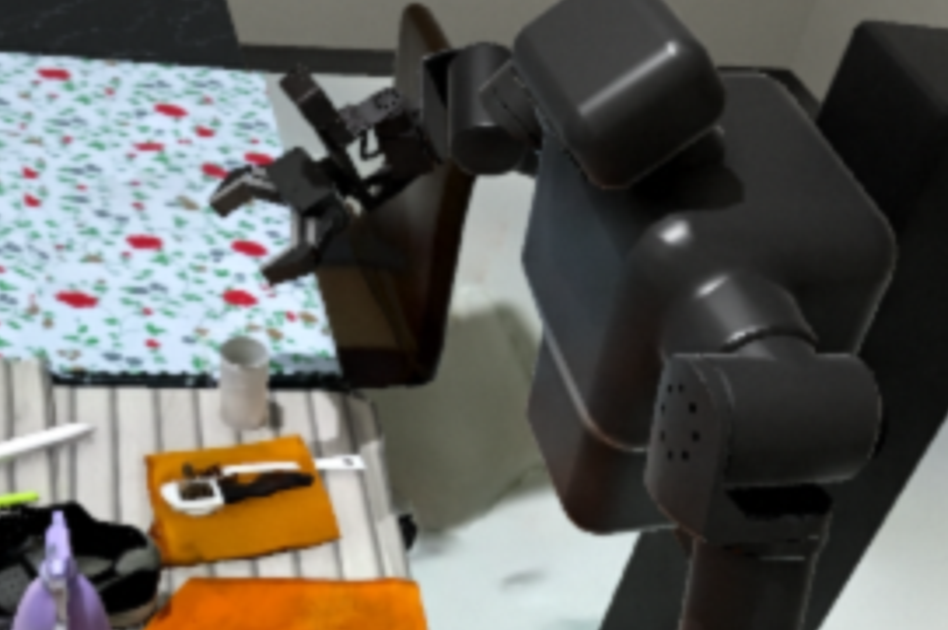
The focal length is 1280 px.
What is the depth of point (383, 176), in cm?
133.8
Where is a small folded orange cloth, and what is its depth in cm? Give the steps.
Position in the image: (309, 519)
Endpoints: (154, 513), (324, 490)
Apparent span = √((324 − 154)² + (513 − 490)²) = 172 px
Real span ≈ 17.4 cm
Depth = focal length × real span ÷ apparent span = 1280 × 17.4 ÷ 172 = 129.5 cm
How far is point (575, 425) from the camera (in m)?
1.07
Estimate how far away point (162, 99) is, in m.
1.85
